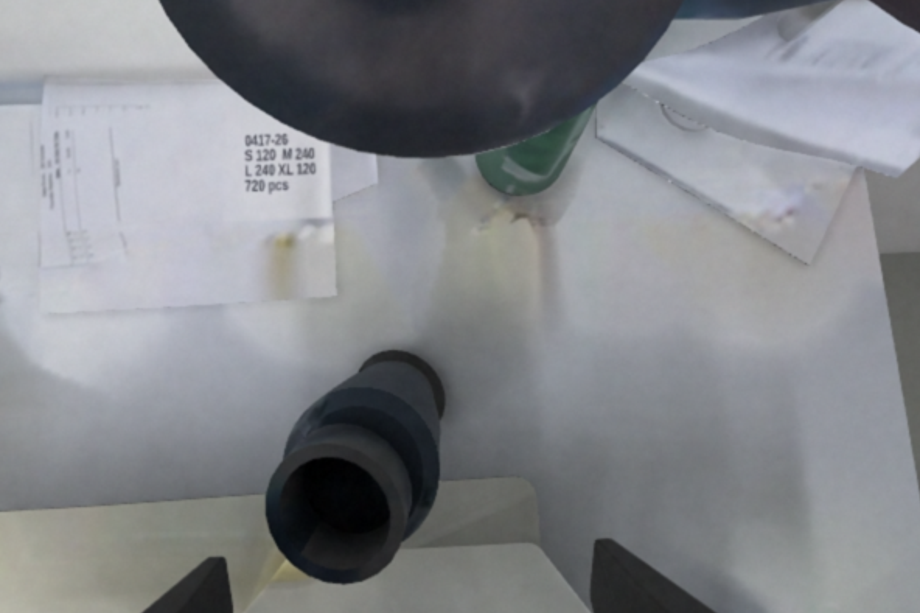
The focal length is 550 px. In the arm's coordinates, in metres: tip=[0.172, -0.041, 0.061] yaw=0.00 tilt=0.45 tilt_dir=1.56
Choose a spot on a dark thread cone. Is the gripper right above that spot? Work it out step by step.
Dark thread cone: pixel (393, 408)
Where the gripper would land: (410, 533)
Error right in the picture ≈ -0.003 m
Error up in the picture ≈ 0.029 m
Picture right, in the arm's axes = (cos(yaw), sin(yaw)) = (cos(0.00), sin(0.00)) = (1.000, 0.000)
Picture up, in the arm's axes = (-sin(yaw), cos(yaw)) = (0.000, 1.000)
Move = error right · picture right + error up · picture up = -0.003 · (1.000, 0.000) + 0.029 · (0.000, 1.000) = (-0.003, 0.029) m
New position = tip + move = (0.172, -0.041) + (-0.003, 0.029) = (0.169, -0.012) m
Distance to move = √((-0.003)² + 0.029²) = 0.029 m
Lined up (within 0.02 m)? 0.029 ≥ 0.02, so no
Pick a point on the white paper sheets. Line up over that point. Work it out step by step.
White paper sheets: pixel (218, 209)
Where the gripper would land: (410, 533)
Error right in the picture ≈ -0.102 m
Error up in the picture ≈ 0.131 m
Picture right, in the arm's axes = (cos(yaw), sin(yaw)) = (cos(0.00), sin(0.00)) = (1.000, 0.000)
Picture up, in the arm's axes = (-sin(yaw), cos(yaw)) = (0.000, 1.000)
Move = error right · picture right + error up · picture up = -0.102 · (1.000, 0.000) + 0.131 · (0.000, 1.000) = (-0.102, 0.131) m
New position = tip + move = (0.172, -0.041) + (-0.102, 0.131) = (0.070, 0.090) m
Distance to move = √((-0.102)² + 0.131²) = 0.166 m
Lined up before moving (within 0.02 m)? 0.166 ≥ 0.02, so no
